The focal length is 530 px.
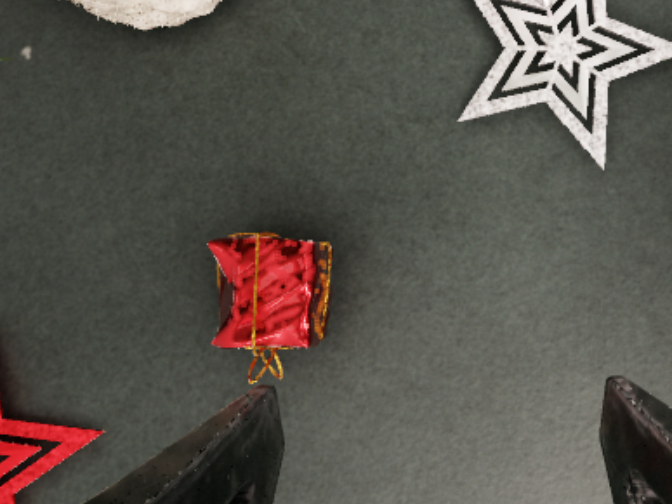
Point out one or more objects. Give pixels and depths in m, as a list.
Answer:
- red gift box ornament (261, 266): 0.175 m
- silver star ornament (560, 53): 0.185 m

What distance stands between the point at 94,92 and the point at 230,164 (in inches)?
2.48

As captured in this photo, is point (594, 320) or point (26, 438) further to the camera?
point (26, 438)

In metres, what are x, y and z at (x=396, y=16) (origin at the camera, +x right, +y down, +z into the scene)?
(0.025, -0.096, 0.207)

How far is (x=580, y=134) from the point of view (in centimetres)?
18.3

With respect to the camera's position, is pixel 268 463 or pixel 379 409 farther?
pixel 379 409

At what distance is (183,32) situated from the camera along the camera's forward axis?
228 millimetres

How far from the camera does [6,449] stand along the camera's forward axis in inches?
8.90

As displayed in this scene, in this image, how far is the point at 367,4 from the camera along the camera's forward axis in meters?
0.210

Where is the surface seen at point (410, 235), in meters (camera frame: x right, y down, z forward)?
(0.030, -0.007, 0.200)

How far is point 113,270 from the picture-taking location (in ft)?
0.745

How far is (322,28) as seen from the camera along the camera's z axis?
21.4cm

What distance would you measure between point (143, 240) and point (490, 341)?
0.137 metres

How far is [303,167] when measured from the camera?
8.35 inches

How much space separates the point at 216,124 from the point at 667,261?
0.183 meters

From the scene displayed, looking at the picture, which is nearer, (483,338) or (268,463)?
(268,463)

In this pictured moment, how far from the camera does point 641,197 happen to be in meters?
0.179

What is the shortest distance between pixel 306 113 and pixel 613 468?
0.169 metres
